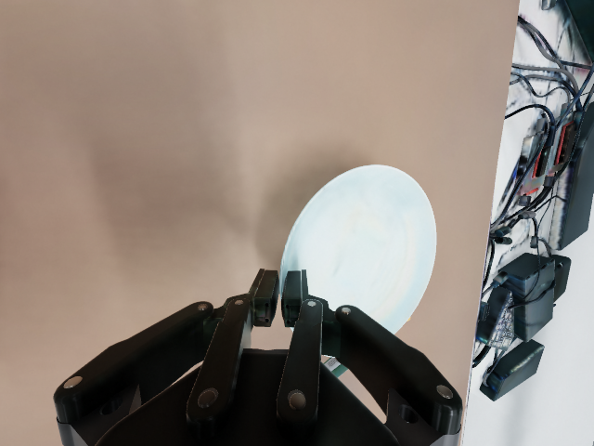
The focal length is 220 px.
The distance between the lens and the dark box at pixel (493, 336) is 41 cm.
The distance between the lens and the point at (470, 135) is 32 cm.
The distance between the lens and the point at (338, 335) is 11 cm.
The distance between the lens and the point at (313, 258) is 20 cm.
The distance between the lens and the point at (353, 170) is 17 cm.
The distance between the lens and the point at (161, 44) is 19 cm.
